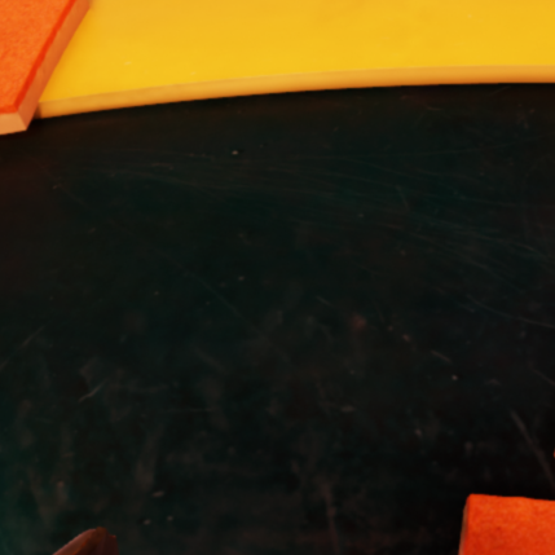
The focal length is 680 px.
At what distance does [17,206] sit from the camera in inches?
13.18

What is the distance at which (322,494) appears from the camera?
225 millimetres

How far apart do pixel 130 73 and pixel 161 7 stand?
6.3 centimetres

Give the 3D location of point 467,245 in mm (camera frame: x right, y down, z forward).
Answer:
(77, -13, 269)

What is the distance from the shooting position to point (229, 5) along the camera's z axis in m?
0.376

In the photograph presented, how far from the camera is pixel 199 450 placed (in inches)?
9.58

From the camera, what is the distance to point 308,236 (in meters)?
0.287

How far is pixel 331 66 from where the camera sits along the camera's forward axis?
12.86 inches

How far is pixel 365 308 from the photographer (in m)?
0.263

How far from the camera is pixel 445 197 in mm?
285

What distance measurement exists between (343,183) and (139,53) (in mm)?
151

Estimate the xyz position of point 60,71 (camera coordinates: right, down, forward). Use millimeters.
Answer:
(-129, -117, 371)

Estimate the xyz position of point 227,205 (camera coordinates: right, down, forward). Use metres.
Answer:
(-0.023, -0.032, 0.306)

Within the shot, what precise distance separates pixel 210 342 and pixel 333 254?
6.2cm

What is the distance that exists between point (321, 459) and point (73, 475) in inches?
3.80

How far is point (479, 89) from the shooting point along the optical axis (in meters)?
0.319

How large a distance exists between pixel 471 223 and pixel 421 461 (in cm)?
10.5
